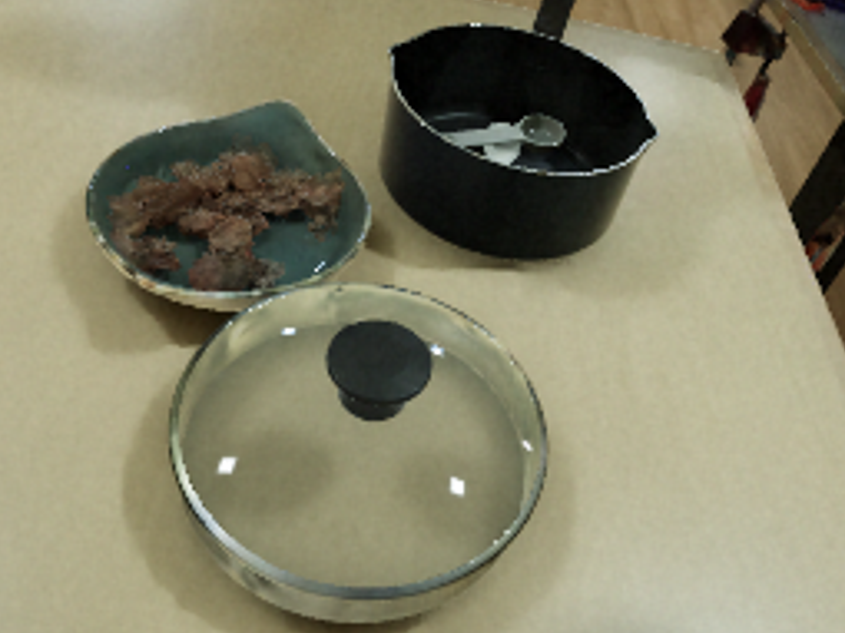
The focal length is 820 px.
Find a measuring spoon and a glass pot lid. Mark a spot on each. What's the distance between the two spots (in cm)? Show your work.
Measuring spoon: pixel (535, 134), depth ≈ 74.4 cm
Glass pot lid: pixel (389, 488), depth ≈ 40.4 cm
Difference in the image plane ≈ 24.3 cm
Depth difference = 74.4 - 40.4 = 34.0 cm
Distance = √(difference in the image plane² + depth difference²) = √(24.3² + 34.0²) = 41.8 cm
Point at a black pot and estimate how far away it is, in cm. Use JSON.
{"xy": [485, 94], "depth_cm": 74.3}
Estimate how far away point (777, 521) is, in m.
0.501
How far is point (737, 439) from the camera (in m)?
0.543
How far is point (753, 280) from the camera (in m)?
0.671
